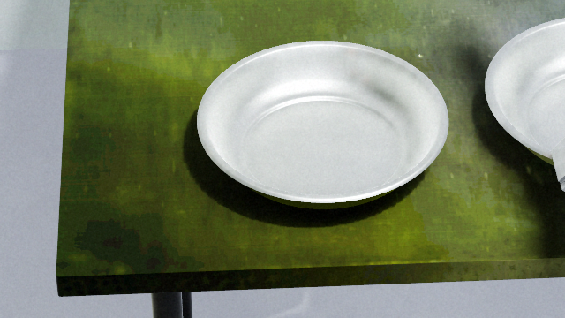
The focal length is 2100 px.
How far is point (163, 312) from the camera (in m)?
1.509
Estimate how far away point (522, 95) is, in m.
1.449
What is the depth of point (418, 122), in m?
1.419
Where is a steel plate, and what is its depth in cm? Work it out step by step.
Location: (281, 102)
Endpoints: (197, 124), (448, 124)
Size in the image = 448 - 197 = 251 px
Actual size ≈ 16.6 cm
Depth = focal length × actual size / size in the image = 2100 × 16.6 / 251 = 138.9 cm
